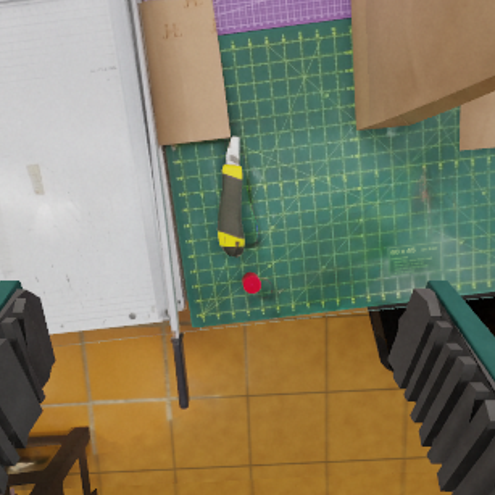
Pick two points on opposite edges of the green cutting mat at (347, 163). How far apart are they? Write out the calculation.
Real size ≈ 46.1 cm
Edges: (171, 185), (461, 149)
Size in the image = √((461 - 171)² + (185 - 149)²) = 292 px
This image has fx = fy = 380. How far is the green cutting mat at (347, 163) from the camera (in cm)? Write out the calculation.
Depth = focal length × real size / size in the image = 380 × 46.1 / 292 = 60.0 cm
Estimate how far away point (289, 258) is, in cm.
62.3
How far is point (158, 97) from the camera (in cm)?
57.2
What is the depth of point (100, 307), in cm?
59.3
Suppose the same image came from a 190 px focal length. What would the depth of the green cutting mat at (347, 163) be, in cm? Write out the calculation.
Depth = focal length × real size / size in the image = 190 × 46.1 / 292 = 30.0 cm
